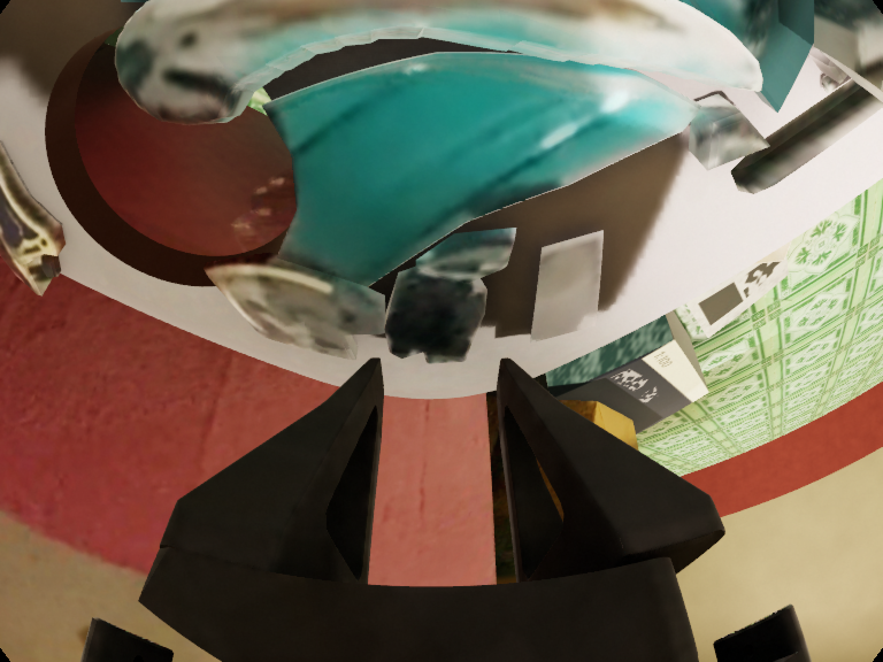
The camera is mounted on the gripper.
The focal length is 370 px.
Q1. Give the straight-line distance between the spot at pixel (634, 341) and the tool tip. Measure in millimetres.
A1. About 415 mm.

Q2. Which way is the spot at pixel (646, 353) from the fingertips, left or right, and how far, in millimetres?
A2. 263 mm right or so.

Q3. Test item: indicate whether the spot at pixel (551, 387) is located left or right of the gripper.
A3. Hmm, right.

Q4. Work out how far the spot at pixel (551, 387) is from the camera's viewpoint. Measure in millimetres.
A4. Somewhere near 524 mm.

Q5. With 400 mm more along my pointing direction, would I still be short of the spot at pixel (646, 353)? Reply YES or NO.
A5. NO

